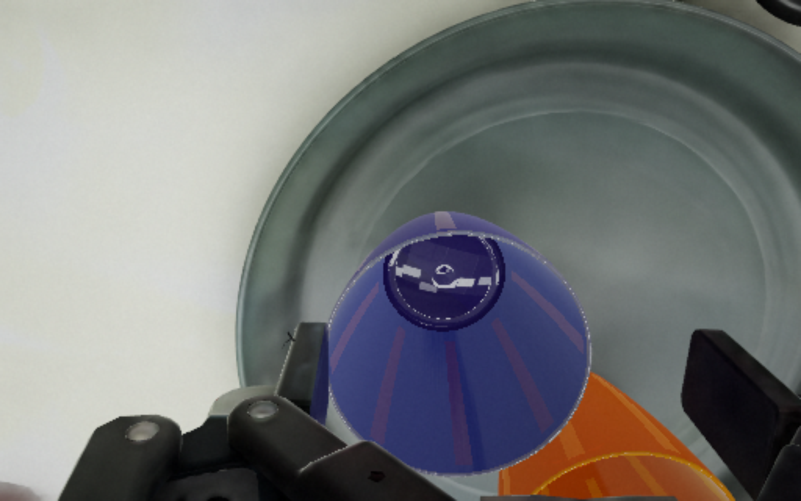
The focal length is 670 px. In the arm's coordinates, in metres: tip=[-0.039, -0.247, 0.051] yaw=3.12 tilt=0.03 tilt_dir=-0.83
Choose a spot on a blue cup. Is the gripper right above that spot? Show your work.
Blue cup: at (435, 331)
Spot straight below the gripper: (464, 237)
Gap right in the image: about -0.010 m
Gap up in the image: about -0.040 m
Image right, in the arm's axes = (cos(yaw), sin(yaw)) = (cos(3.12), sin(3.12)) = (-1.000, 0.022)
Image up, in the arm's axes = (-sin(yaw), cos(yaw)) = (-0.022, -1.000)
Move = gap right * image right + gap up * image up = -0.010 * (-1.000, 0.022) + (-0.040) * (-0.022, -1.000) = (0.011, 0.040) m
Goal = tip + move = (-0.039, -0.247) + (0.011, 0.040) = (-0.028, -0.207) m
Length of the move = sqrt(0.011^2 + 0.040^2) = 0.041 m
Lined up (within 0.02 m)? 0.041 >= 0.02, so no
